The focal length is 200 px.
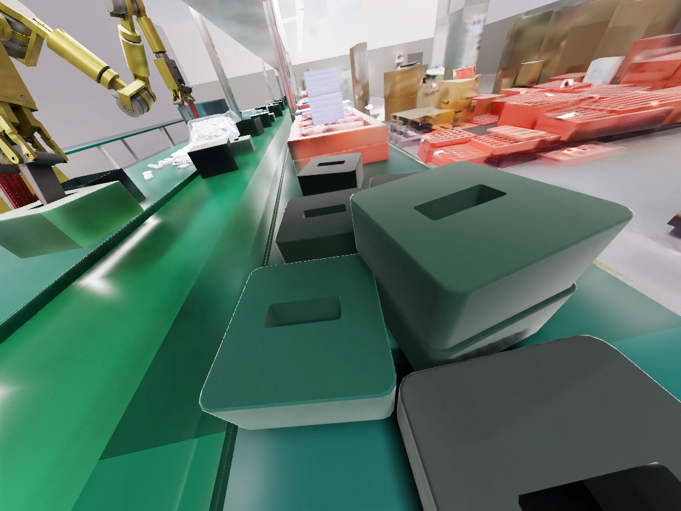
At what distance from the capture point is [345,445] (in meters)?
0.121

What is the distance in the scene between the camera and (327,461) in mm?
117

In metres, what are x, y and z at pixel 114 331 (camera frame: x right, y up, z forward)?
(-0.241, -0.081, 0.215)

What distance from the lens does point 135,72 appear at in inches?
32.25

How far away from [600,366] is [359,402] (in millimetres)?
111

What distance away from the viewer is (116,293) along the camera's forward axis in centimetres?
26.4

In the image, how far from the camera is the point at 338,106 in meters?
0.497

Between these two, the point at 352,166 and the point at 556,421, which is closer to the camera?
the point at 556,421

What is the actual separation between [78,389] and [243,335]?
0.178m

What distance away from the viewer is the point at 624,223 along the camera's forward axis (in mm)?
90

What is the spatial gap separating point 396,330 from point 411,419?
0.215ft

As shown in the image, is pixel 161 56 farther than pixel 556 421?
Yes

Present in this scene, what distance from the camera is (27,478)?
13.2cm

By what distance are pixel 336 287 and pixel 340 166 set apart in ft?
0.901

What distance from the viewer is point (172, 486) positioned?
0.392 feet

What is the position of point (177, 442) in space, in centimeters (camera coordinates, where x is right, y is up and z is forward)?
(-10.8, -12.4, 13.5)

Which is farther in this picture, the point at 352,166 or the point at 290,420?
the point at 352,166
